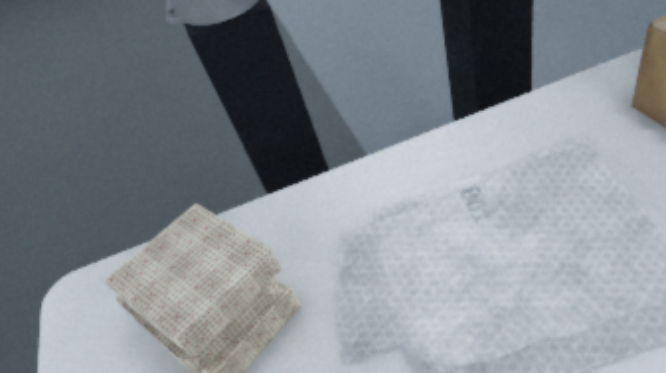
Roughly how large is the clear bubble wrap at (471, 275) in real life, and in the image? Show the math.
Actual size ~ 30.5 cm
Edge pixels: (336, 322), (648, 215)
Apparent size = sqrt((648 - 336)**2 + (322 - 215)**2) = 330 px
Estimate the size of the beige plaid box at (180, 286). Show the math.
Actual size ~ 10.3 cm
Edge pixels: (146, 321), (238, 229)
Apparent size = sqrt((238 - 146)**2 + (321 - 229)**2) = 130 px
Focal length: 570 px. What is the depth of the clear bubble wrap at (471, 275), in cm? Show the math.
Depth = focal length * actual size / apparent size = 570 * 30.5 / 330 = 52.7 cm
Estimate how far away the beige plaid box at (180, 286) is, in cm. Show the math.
Depth = focal length * actual size / apparent size = 570 * 10.3 / 130 = 45.2 cm
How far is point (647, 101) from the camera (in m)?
0.610
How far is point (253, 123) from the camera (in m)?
1.069
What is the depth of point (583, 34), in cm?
204.9
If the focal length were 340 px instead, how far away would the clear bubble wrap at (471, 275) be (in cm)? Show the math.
Depth = focal length * actual size / apparent size = 340 * 30.5 / 330 = 31.4 cm
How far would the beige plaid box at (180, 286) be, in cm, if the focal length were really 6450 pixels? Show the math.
Depth = focal length * actual size / apparent size = 6450 * 10.3 / 130 = 511.0 cm
